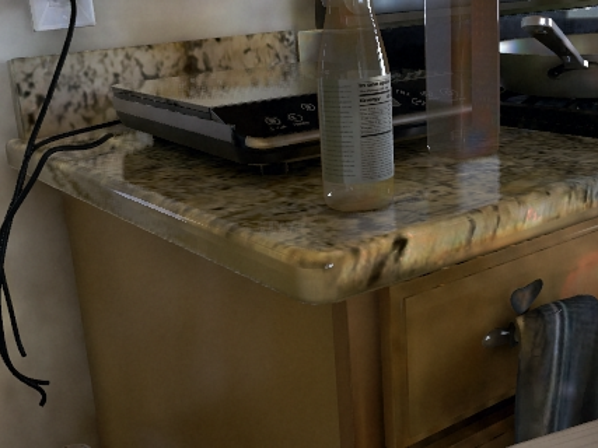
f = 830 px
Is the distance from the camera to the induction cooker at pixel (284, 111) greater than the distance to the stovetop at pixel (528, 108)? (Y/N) N
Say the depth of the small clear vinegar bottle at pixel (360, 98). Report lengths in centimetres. 59.0 cm
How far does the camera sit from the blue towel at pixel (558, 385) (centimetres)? 65.8 cm
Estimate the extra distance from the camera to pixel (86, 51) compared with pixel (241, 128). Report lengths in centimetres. 33.2 cm
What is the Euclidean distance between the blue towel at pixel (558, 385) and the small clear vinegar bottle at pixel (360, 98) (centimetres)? 28.2 cm
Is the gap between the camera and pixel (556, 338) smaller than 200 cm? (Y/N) Y
